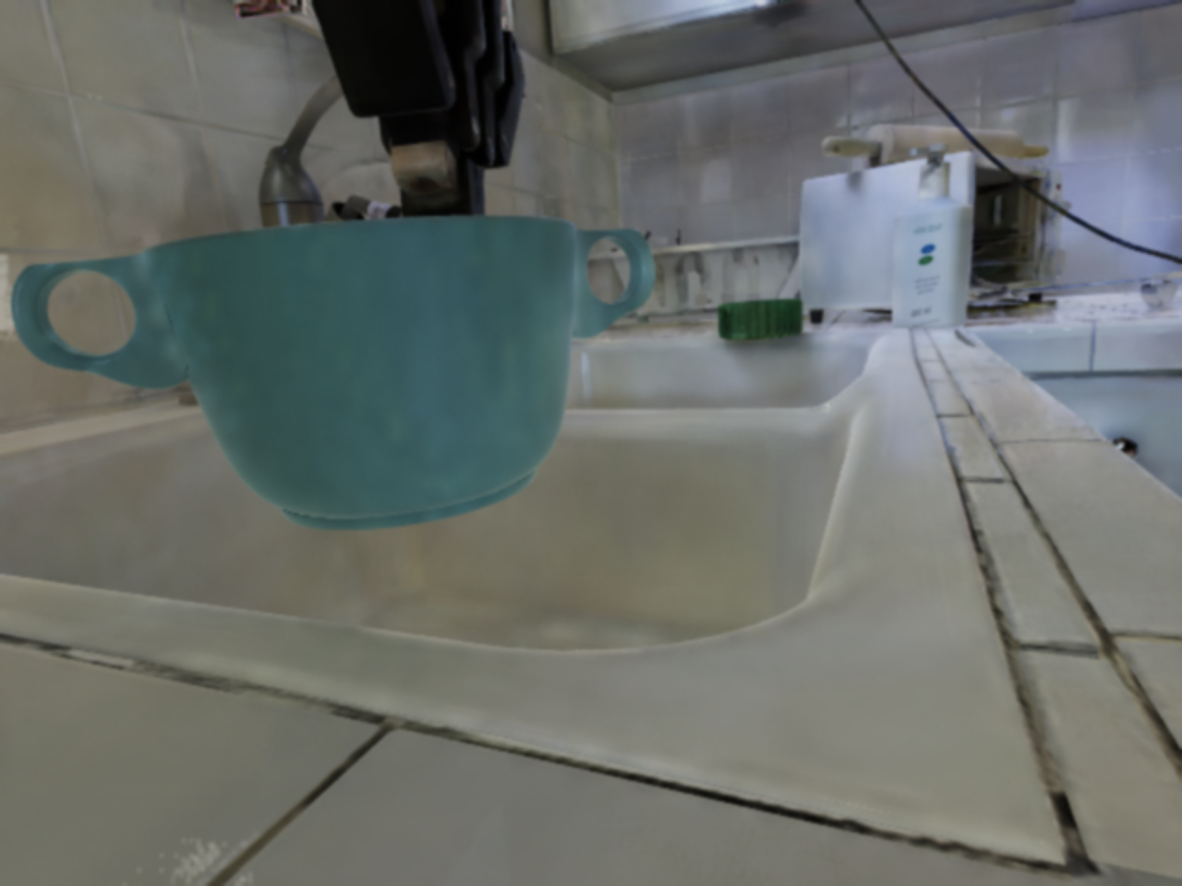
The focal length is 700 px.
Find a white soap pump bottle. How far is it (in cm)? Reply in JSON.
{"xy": [940, 263], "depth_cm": 77.1}
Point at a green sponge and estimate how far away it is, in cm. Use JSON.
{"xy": [741, 322], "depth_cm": 82.5}
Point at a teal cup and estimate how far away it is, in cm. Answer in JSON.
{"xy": [327, 349], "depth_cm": 13.0}
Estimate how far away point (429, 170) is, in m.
0.196
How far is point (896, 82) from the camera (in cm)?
128.9
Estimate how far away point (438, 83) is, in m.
0.178
